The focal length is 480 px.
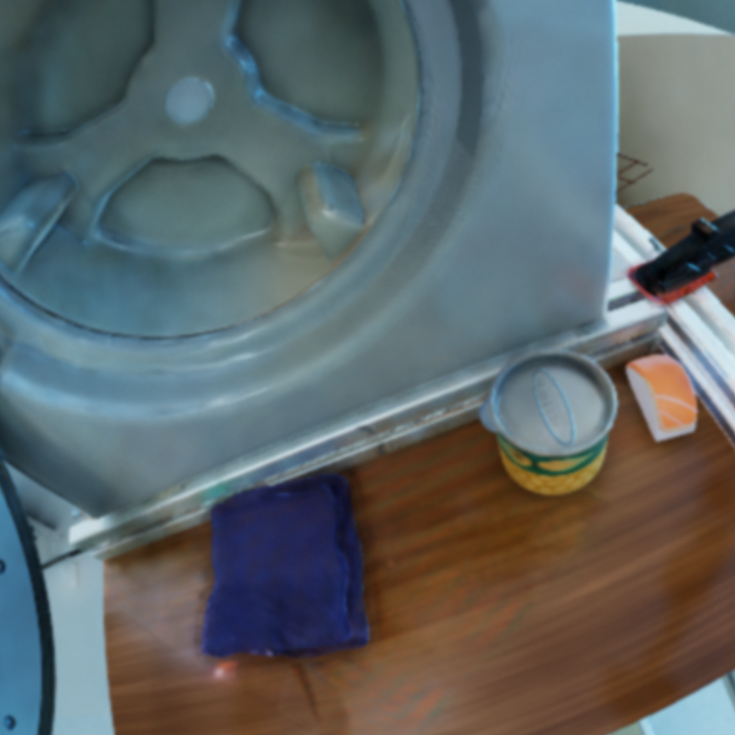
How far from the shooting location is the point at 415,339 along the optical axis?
24.5 cm

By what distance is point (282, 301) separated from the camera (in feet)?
0.871

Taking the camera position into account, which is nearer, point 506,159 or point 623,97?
point 506,159

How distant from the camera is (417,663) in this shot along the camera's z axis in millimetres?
213

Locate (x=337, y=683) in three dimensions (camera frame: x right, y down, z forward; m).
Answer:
(-0.023, 0.169, 0.219)

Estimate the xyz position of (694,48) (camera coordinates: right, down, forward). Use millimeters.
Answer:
(280, -314, 298)

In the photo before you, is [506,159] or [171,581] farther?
[171,581]

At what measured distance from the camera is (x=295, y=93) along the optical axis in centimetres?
25.7

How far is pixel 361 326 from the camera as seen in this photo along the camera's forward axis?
24.0cm

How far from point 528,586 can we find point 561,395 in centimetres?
10.4

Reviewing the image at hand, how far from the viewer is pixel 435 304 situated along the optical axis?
0.756 feet

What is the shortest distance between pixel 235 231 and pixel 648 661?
1.179 ft

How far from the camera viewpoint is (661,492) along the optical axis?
22.2 cm

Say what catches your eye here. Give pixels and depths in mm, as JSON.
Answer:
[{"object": "can", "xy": [539, 468], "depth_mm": 223}, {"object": "container", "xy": [555, 395], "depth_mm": 236}, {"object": "dark purple cloth", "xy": [288, 586], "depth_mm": 248}]

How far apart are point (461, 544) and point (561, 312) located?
143mm

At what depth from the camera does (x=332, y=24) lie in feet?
0.750

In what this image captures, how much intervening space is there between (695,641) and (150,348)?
1.083ft
